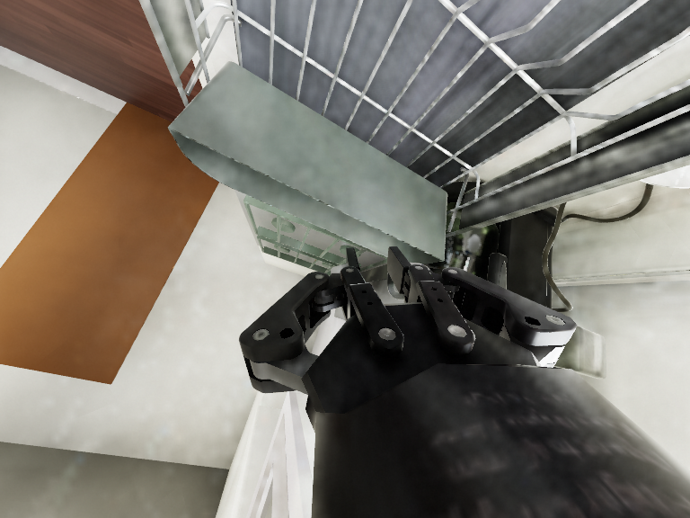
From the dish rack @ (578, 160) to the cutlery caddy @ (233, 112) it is 30.4cm.
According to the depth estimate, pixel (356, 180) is 23.7cm from the camera.
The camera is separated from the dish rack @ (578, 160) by 17.4cm.
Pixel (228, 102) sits 19.9cm from the camera.
